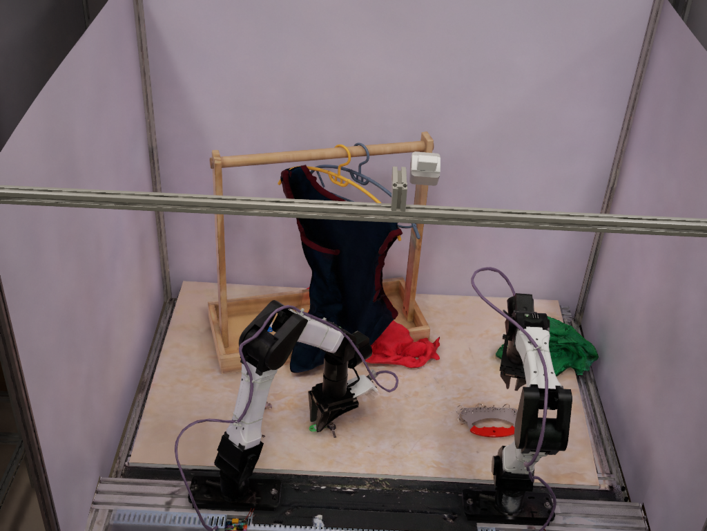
If I drew a straight line from the blue grey clothes hanger seen at (360, 181) to the spot at pixel (548, 494), how long would it be in cm? Just the number. 87
How far does the yellow clothes hanger seen at (346, 163) sit from the spot at pixel (380, 71) in cm? Just the number. 28
What's the length of the vector from the spot at pixel (372, 49) to the spot at pixel (33, 386) in cm? Just the number. 118
Checking: how far is the blue grey clothes hanger seen at (360, 181) from my camera right now in cm? Just the number. 224
camera distance: the spot at pixel (568, 461) less than the spot at pixel (33, 386)? Write 1 for yes and 0 for no. 0
The spot at pixel (365, 254) to the spot at pixel (527, 375), how far in cm? Just the number. 65
